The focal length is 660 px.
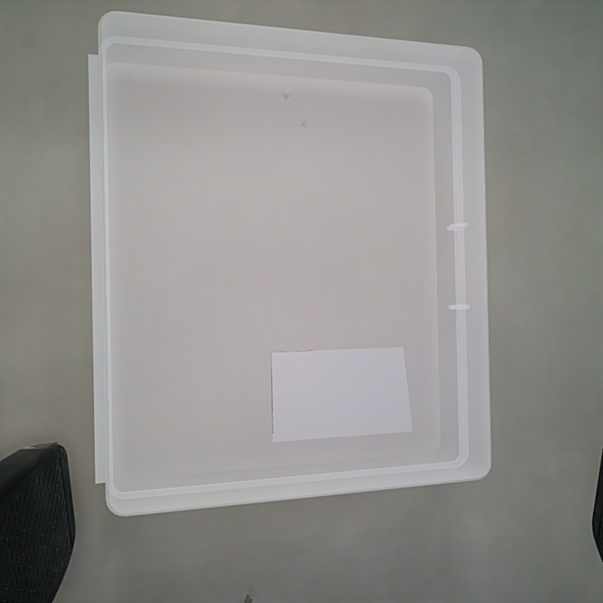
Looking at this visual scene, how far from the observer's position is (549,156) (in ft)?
0.664

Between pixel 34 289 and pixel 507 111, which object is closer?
pixel 34 289

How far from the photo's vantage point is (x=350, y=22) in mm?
185

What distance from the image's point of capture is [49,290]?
0.162 meters

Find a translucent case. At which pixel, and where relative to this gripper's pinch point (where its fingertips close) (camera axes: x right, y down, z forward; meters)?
[318, 216], offset (-0.002, -0.053, 0.029)

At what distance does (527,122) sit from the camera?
0.200 meters

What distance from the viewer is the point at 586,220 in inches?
8.11

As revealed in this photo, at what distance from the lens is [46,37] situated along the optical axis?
163 millimetres

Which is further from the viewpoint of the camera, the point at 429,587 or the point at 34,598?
the point at 429,587

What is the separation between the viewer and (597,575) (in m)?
0.205

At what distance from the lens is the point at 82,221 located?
16.4cm

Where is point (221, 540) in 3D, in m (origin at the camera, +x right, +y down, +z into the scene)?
(-0.021, 0.063, 0.173)

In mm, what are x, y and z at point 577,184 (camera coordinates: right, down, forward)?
(86, -37, 205)

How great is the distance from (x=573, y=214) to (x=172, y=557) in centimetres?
15.4

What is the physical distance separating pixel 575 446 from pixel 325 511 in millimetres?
83

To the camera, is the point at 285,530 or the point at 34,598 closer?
the point at 34,598

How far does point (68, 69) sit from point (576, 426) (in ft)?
0.582
